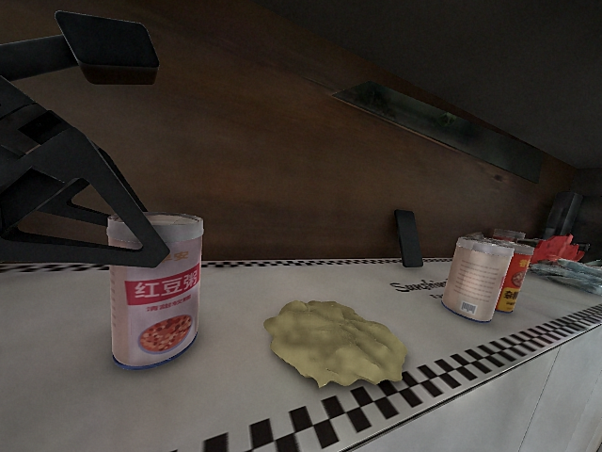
Q1. Please report the distance between the lens and the olive-yellow cloth at 324,356. No need to be exact.
A1. About 7 inches.

Q2. How far apart, point to point, are the olive-yellow cloth at 324,356 and the pale pink can at 139,327? No need to be exact.
A2. approx 6 inches

Q3. Roughly how far is the snack bag at 571,283 from the spot at 83,56 in the actual scene? No need to be exact.
A3. Straight line: 39 inches.

Q4. Using depth, how far is the spot at 507,305 from the spot at 583,27? No need to be exact.
A4. They're about 18 inches apart.

Q5. How much more distant from the viewpoint is the snack bag at 571,283 than the pale pink can at 139,327? No need to be exact.
A5. Approximately 15 inches.

